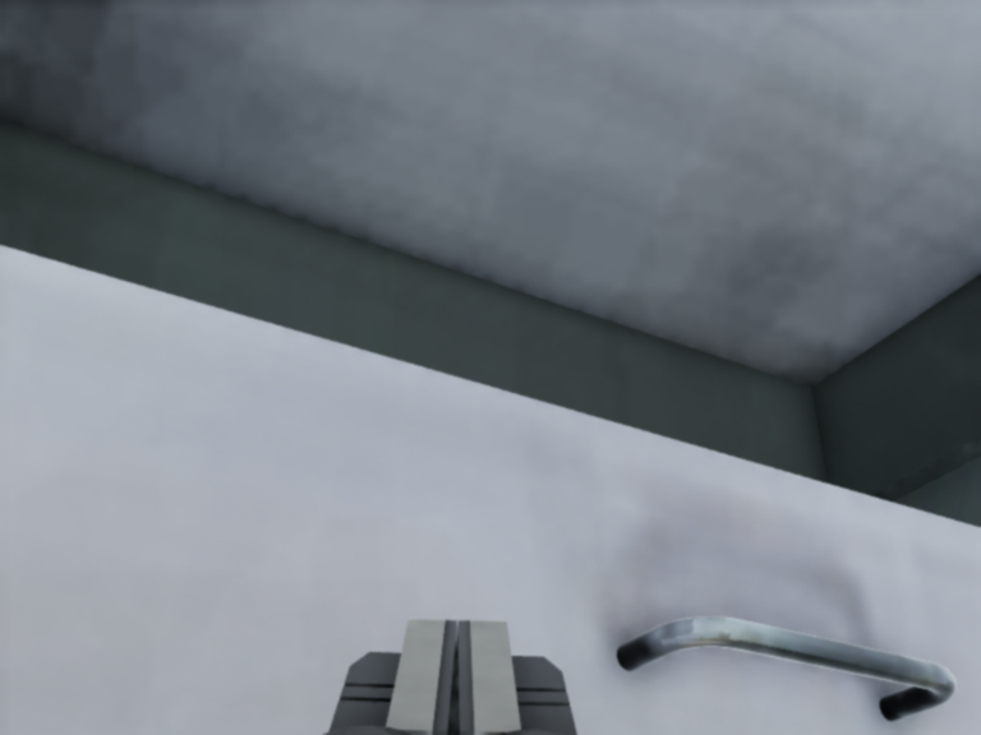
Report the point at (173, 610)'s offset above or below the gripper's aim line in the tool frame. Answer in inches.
0.7 in down

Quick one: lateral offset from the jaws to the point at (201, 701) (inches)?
2.1 in to the left

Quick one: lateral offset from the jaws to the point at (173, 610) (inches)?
2.4 in to the left

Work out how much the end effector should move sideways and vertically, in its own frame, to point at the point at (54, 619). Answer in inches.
3.2 in to the left and 0.6 in down

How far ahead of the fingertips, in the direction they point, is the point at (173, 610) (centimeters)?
8.6 cm

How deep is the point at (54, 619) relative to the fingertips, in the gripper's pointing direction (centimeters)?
7.5 cm

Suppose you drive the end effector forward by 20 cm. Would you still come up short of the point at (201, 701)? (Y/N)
N

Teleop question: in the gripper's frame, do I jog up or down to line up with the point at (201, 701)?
down

